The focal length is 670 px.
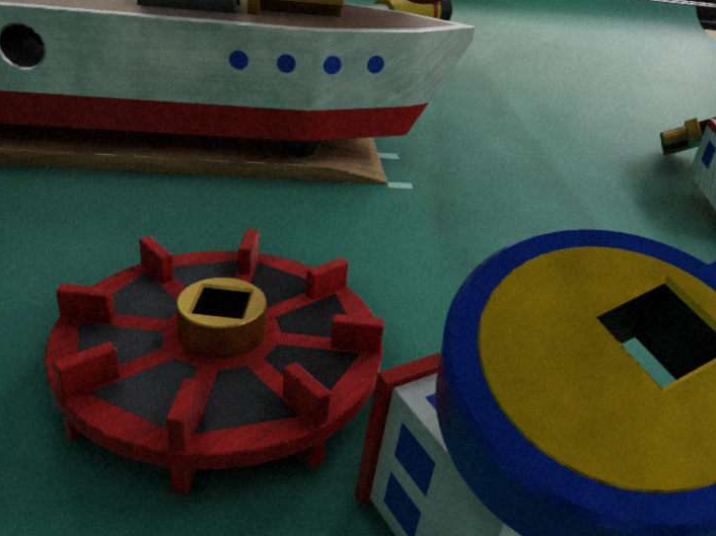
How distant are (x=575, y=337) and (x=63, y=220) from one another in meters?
0.171

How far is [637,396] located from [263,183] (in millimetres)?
184

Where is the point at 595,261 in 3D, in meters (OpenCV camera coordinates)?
(0.027, -0.001, 0.077)

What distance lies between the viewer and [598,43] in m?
0.505

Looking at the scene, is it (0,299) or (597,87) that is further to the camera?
(597,87)

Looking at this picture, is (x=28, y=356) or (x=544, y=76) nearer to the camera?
(x=28, y=356)

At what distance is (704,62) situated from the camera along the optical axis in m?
0.484

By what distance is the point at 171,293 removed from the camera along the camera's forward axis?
5.96 inches

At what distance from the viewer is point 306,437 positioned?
0.119 m

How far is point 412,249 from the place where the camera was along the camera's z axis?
0.204 metres

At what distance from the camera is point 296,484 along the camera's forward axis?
124mm

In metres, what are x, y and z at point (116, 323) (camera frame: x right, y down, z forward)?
(-0.050, 0.012, 0.140)

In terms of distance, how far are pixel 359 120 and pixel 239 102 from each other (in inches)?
1.64

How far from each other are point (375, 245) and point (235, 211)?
4.7 centimetres

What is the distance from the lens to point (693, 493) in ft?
0.194

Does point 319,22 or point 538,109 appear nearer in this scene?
point 319,22

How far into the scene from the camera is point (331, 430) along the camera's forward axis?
4.84 inches
